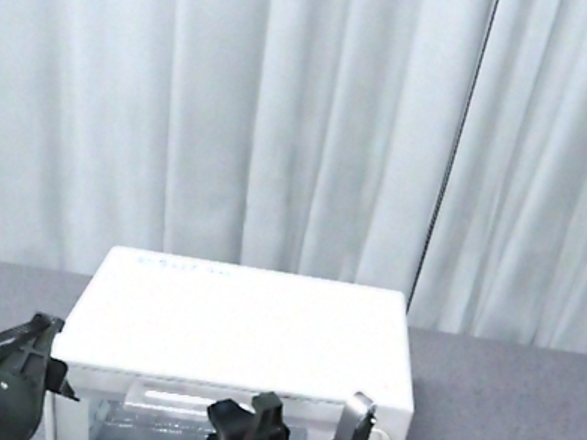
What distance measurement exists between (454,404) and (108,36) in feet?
2.311

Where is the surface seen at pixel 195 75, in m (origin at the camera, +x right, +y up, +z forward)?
(-0.126, 0.194, 0.932)

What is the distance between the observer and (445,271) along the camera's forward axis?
1072 mm

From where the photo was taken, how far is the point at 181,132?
38.47 inches

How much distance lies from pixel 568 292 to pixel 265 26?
664mm

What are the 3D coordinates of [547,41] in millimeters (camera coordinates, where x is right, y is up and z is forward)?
(342, 240, 872)

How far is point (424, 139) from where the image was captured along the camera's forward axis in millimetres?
938

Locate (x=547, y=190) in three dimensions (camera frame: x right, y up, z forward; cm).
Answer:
(37.8, 4.3, 96.2)

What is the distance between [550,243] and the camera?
1.026 m

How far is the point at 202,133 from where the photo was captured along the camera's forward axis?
973 mm

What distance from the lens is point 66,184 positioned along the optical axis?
1073 millimetres

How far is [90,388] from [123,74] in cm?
46.1

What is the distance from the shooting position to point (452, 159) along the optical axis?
96.7cm

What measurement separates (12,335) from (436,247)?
706mm

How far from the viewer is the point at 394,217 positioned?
101.2 centimetres

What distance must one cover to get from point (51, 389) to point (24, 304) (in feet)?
1.742

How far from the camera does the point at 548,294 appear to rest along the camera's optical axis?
3.643 ft
